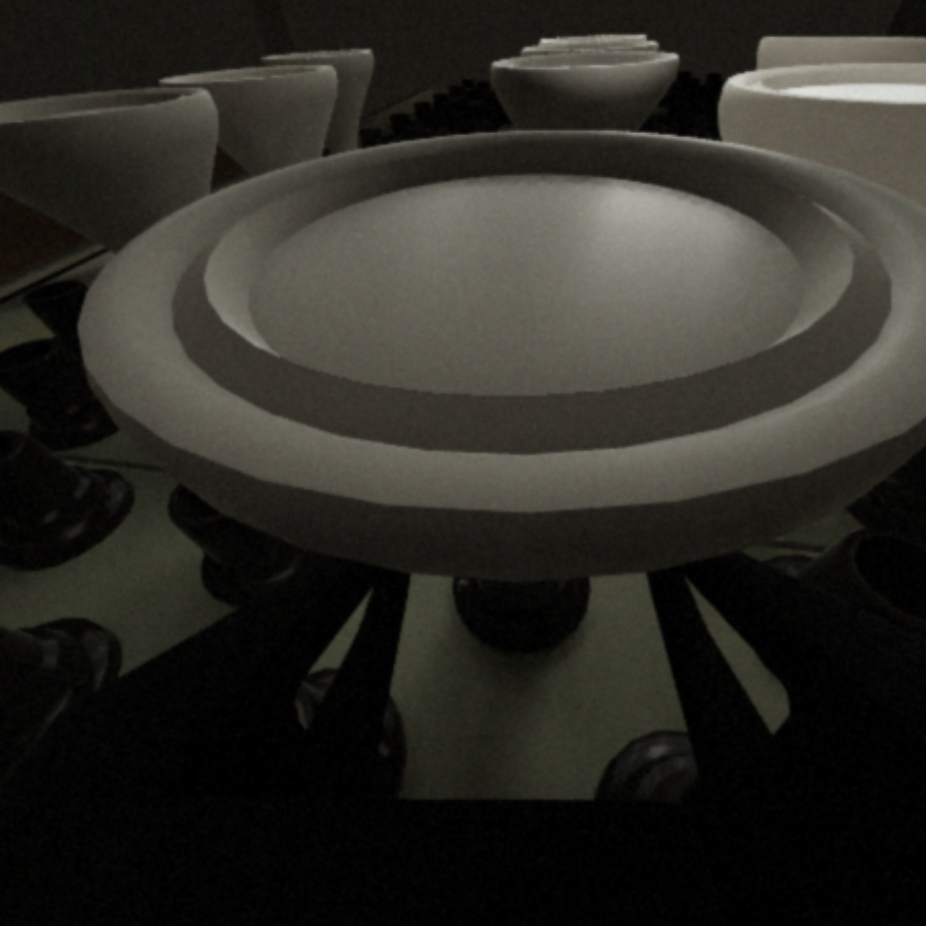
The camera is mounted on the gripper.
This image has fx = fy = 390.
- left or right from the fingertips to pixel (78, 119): left
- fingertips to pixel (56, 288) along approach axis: 0.224 metres
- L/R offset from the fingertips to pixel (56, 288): left: 0.347 metres
